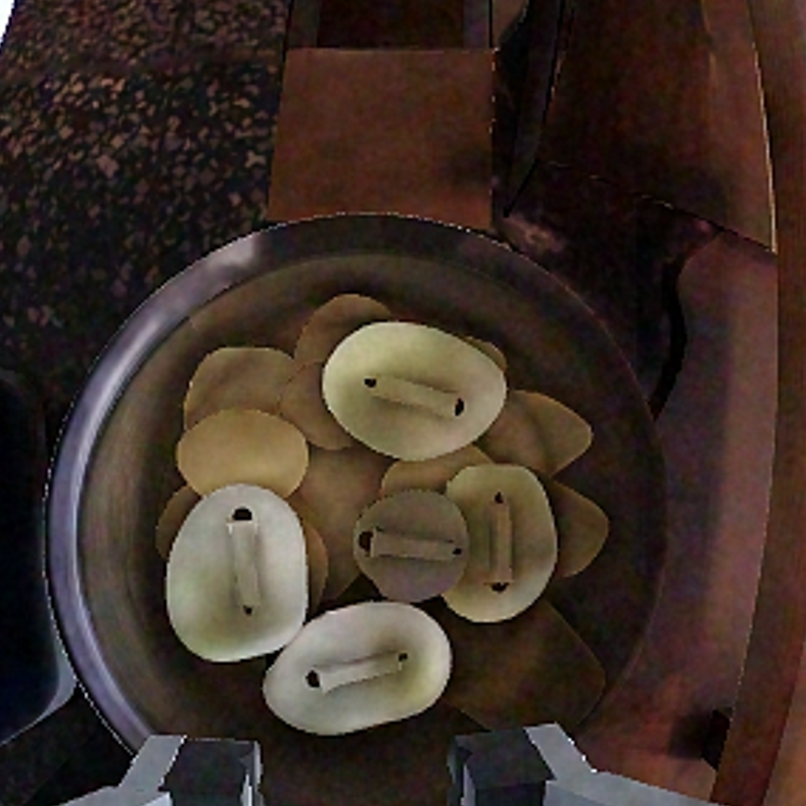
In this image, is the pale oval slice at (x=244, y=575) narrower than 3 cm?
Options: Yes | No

No

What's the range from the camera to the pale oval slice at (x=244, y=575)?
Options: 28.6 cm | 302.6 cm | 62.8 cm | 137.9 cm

28.6 cm

